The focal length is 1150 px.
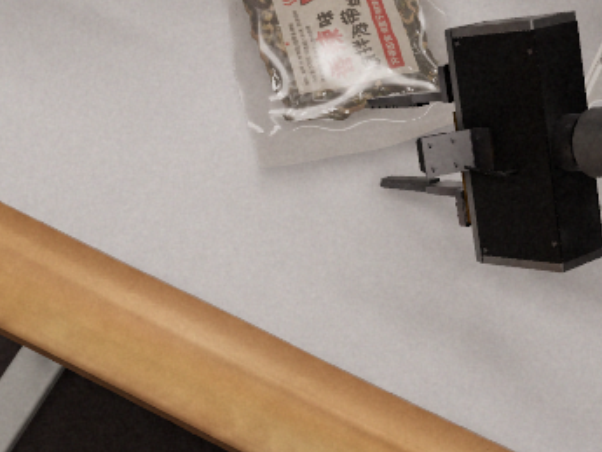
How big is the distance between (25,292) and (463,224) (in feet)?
1.073

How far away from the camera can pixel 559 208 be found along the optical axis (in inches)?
28.39

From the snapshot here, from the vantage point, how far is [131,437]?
4.782ft

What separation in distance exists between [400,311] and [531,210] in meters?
0.151

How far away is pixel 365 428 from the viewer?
2.700 ft

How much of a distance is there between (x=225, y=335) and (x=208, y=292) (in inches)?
1.40

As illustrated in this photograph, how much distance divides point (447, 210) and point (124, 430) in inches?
28.23

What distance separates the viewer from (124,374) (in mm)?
833

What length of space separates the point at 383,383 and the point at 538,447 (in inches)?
4.58

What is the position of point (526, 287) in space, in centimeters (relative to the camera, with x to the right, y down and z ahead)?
(16.8, 4.6, 85.9)

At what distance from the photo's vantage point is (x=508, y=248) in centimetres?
76.0

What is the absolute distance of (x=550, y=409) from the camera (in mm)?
815

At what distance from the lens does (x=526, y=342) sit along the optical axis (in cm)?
83.8

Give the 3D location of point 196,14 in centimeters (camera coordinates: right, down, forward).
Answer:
(-8.8, -17.7, 96.4)

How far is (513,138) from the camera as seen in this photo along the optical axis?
732 mm

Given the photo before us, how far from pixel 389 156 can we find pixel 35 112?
281 mm

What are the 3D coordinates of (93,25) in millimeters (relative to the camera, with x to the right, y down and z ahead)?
(-172, -166, 953)

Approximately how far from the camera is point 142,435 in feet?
4.787
